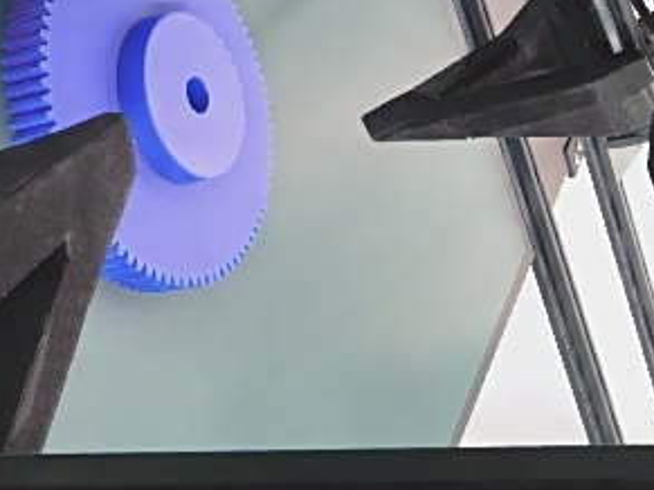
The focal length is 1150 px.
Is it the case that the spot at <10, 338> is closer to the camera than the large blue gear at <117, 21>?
Yes
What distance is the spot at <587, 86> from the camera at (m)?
0.349 metres
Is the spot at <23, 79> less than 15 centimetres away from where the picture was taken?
No
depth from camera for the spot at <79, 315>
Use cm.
15.3 centimetres
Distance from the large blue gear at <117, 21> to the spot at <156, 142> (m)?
0.040 metres
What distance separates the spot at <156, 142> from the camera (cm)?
35.7 centimetres
